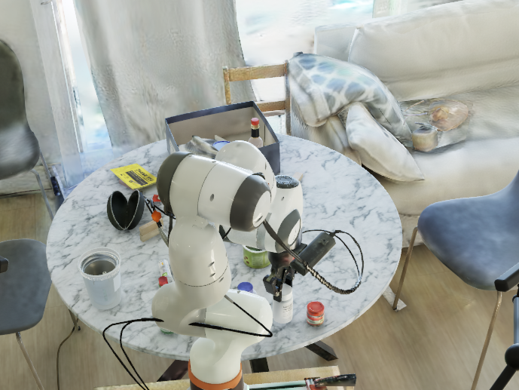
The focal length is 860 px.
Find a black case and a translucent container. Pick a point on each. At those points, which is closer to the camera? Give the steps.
Black case: pixel (132, 209), depth: about 266.0 cm
Translucent container: pixel (99, 287), depth: about 227.3 cm
Depths: 227.3 < 266.0
Closer: translucent container
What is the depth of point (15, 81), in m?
3.614
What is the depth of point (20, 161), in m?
3.445
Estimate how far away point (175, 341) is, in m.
2.229
